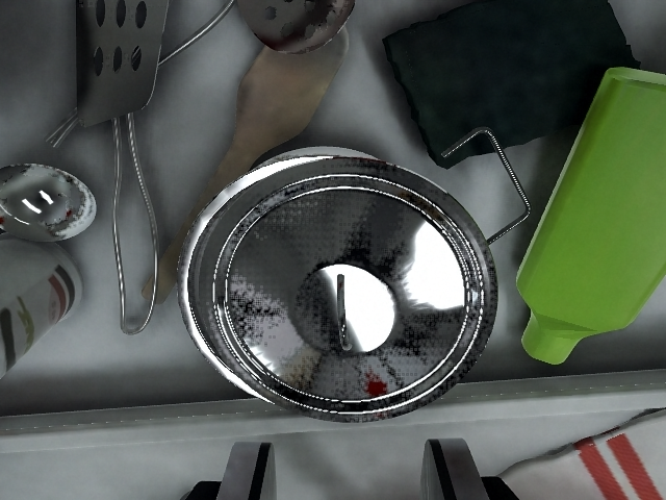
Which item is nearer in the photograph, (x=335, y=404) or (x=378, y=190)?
(x=378, y=190)

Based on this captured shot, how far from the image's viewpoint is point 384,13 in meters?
0.149

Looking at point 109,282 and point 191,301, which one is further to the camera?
point 109,282

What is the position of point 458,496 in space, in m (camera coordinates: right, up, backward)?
(0.019, -0.038, -0.069)

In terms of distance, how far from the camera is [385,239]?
0.448 ft

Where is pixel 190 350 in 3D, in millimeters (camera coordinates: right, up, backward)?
(-66, -47, -206)

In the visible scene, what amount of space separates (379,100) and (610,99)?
7.2 centimetres

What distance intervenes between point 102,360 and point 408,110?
0.177m

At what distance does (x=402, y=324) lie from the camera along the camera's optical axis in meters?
0.145

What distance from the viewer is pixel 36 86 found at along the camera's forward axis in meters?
0.159

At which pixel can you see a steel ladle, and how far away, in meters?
(52, 217), 0.161 meters

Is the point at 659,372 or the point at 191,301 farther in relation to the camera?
the point at 659,372

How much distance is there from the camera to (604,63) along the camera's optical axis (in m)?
0.139

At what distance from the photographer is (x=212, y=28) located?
0.152 meters

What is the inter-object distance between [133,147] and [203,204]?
0.104 ft

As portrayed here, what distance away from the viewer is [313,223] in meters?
0.137

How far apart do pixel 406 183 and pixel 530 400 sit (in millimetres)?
109

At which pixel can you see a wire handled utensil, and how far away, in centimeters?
(112,89), 15.0 centimeters

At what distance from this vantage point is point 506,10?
0.438 ft

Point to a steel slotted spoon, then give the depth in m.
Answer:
[291,42], 0.143 m
